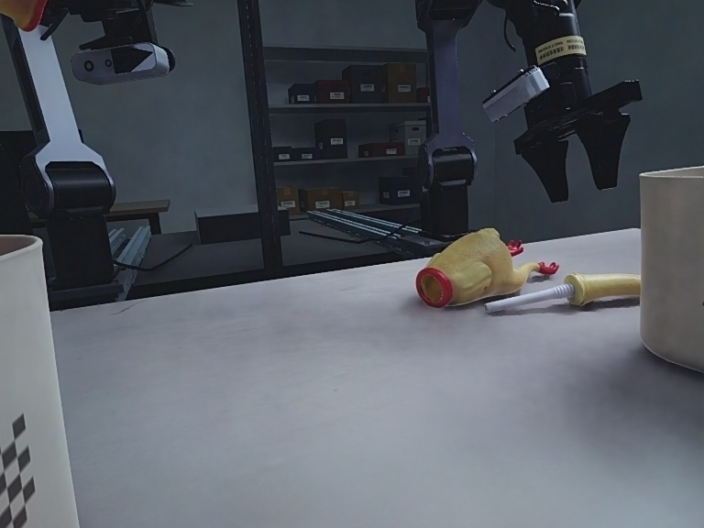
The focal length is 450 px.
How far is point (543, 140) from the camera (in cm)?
53.1
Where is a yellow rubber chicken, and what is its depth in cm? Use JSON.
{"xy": [471, 268], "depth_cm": 50.9}
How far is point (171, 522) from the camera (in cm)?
22.2
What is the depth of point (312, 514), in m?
0.22
